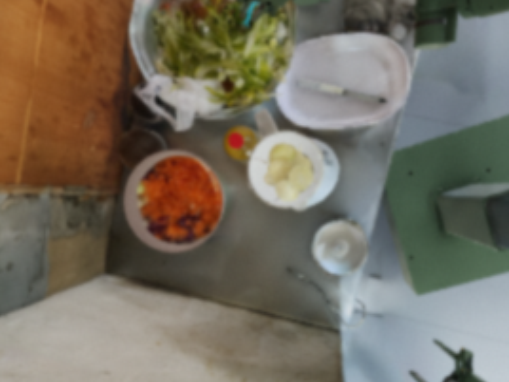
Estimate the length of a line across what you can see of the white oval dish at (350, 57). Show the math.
Real span ≈ 22.3 cm
Opposite edges: (342, 34), (342, 127)
Span in the image = 127 - 34 = 93 px
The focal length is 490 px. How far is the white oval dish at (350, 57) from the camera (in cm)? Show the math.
Distance = focal length × real span / span in the image = 490 × 22.3 / 93 = 117.5 cm
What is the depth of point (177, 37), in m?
1.230
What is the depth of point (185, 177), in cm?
129.0
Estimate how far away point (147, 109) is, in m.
1.298
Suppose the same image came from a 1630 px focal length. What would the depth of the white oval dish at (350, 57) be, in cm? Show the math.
Distance = focal length × real span / span in the image = 1630 × 22.3 / 93 = 390.8 cm
